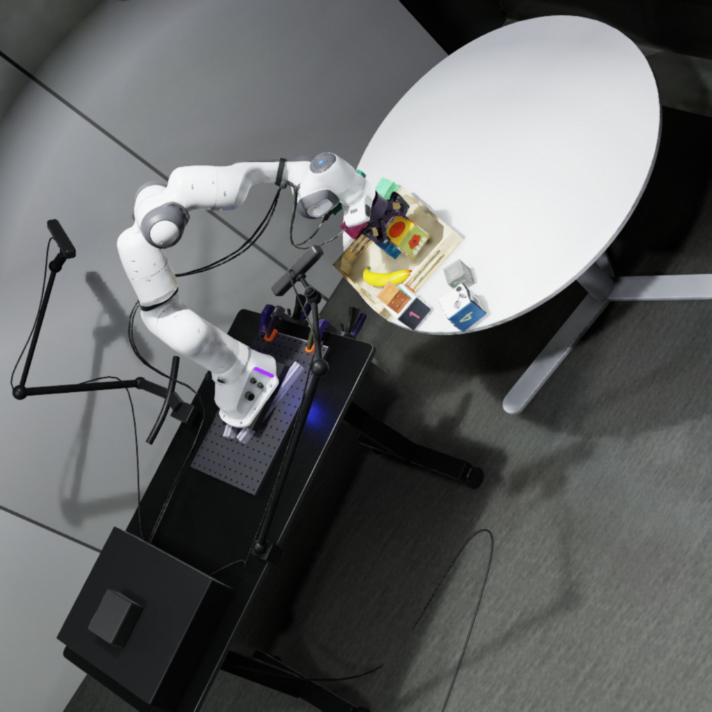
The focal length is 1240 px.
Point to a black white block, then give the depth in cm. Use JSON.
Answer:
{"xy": [411, 310], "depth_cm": 326.7}

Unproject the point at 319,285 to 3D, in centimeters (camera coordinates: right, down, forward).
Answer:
(-13.6, -26.4, 463.3)

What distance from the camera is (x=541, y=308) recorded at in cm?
405.7

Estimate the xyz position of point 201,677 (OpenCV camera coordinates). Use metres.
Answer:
(-0.400, 0.831, 3.205)

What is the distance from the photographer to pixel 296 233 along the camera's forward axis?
448.7cm

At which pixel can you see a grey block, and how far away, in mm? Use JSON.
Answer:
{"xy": [460, 270], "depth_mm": 3233}

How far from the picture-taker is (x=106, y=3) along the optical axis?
148.07 inches

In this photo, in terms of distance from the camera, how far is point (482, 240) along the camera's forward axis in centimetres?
330.5

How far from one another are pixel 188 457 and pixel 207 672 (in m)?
0.646

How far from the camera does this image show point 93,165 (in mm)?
3914

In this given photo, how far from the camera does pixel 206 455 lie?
3554 millimetres

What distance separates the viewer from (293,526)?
4297 millimetres

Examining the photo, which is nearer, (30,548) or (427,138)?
(427,138)

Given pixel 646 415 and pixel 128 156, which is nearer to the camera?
pixel 646 415

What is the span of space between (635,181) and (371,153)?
944 millimetres

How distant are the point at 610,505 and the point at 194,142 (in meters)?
1.785

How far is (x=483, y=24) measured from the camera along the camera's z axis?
185.75 inches

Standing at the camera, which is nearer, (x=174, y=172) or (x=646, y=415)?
(x=174, y=172)

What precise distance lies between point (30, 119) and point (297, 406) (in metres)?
1.228
